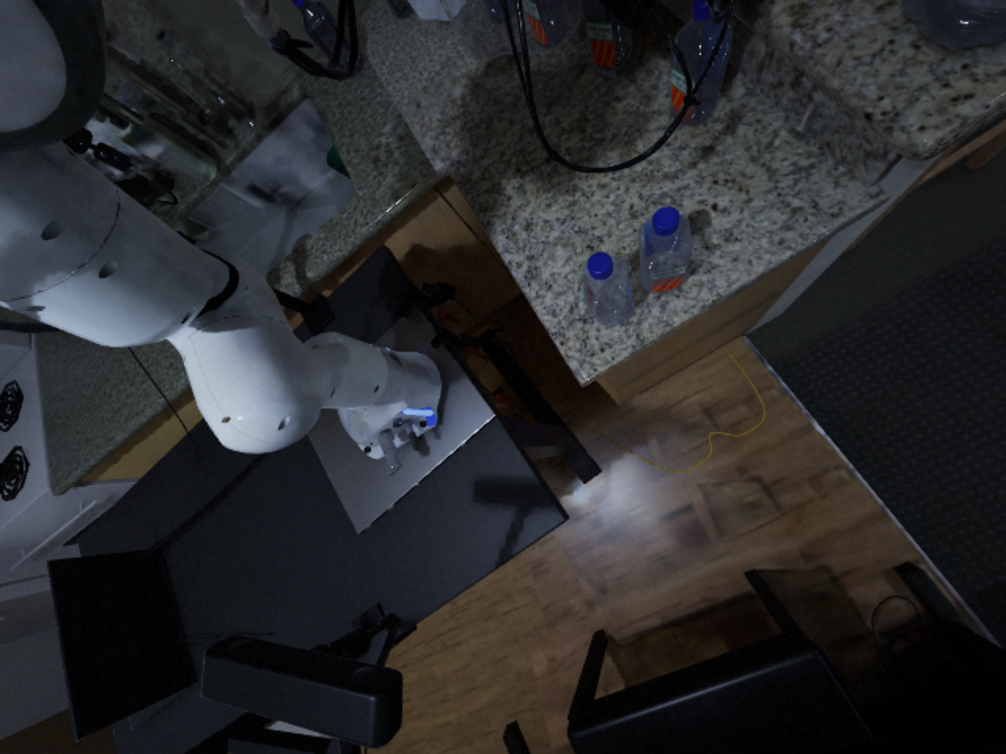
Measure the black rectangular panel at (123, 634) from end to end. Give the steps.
Physical size ≈ 42.0 cm
Edge pixels: (111, 553), (138, 727)
Size in pixels = √((138 - 111)² + (727 - 553)²) = 176 px
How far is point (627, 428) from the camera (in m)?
1.412
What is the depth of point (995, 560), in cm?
103.3
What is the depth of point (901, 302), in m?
1.187
